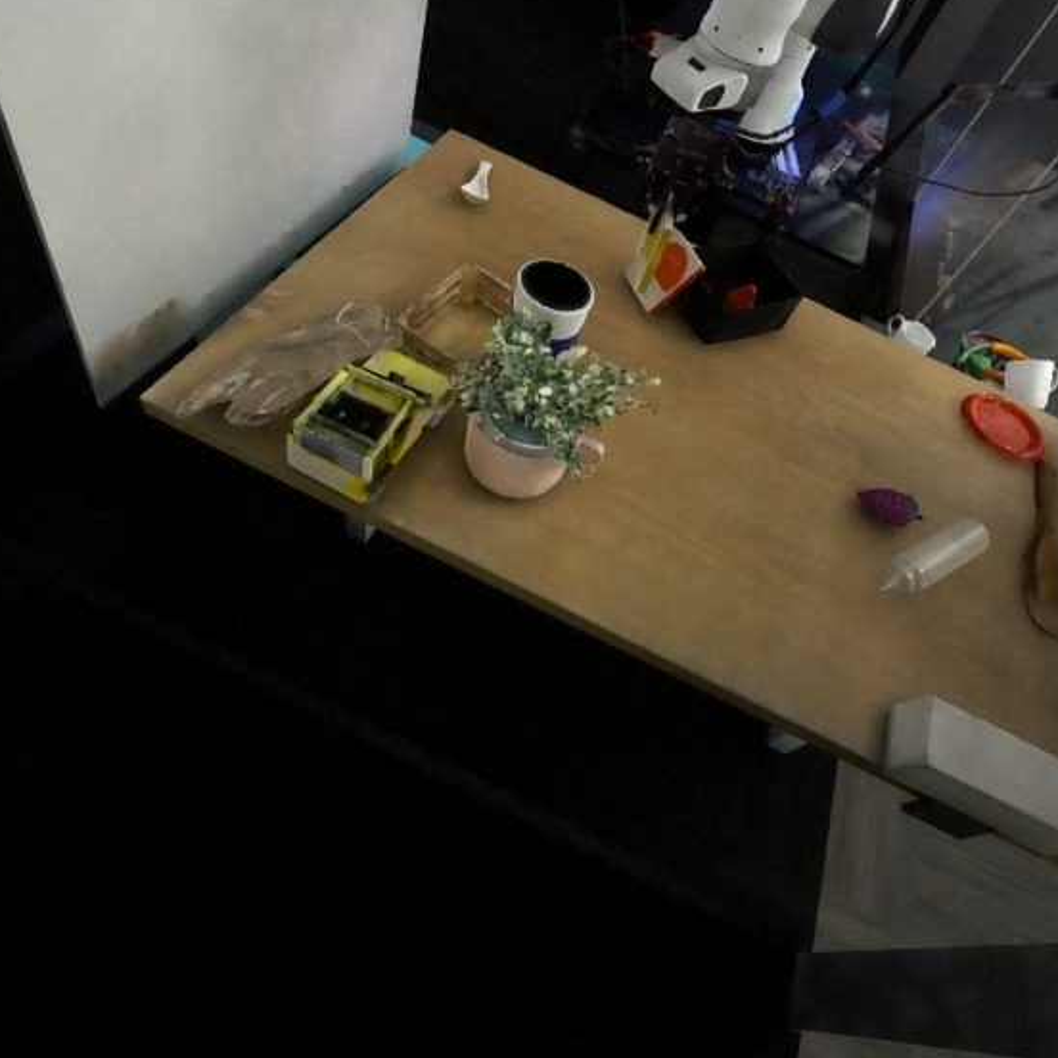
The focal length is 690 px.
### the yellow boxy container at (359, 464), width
Approximately 4.5 inches.

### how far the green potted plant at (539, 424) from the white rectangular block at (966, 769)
Approximately 21.3 inches.

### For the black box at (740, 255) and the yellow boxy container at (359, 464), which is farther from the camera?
The black box.

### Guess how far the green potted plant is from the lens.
Approximately 26.9 inches.

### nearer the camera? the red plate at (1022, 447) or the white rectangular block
The white rectangular block.

